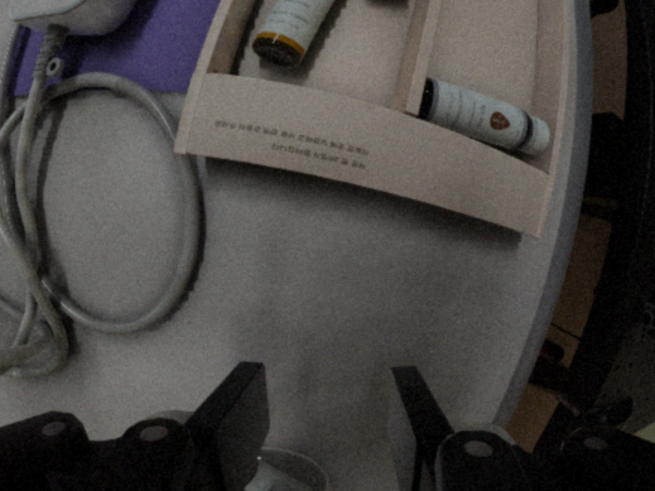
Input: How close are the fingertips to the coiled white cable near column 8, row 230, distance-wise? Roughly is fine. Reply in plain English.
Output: 0.18 meters away.
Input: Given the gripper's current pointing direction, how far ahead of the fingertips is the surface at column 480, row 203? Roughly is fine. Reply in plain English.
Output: 0.06 meters along the approach axis.
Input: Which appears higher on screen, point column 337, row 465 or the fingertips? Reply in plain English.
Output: The fingertips are higher in the 2D image.
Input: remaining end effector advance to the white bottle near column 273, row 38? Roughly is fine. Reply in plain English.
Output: 0.03 meters from the fingertips.
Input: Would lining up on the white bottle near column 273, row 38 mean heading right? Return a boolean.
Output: False
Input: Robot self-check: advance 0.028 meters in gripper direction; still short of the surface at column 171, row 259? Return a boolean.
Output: True
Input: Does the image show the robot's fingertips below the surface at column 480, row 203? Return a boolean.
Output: True.
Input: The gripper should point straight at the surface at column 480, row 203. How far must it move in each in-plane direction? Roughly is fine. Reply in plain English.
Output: 0.07 meters right and 0.06 meters up.
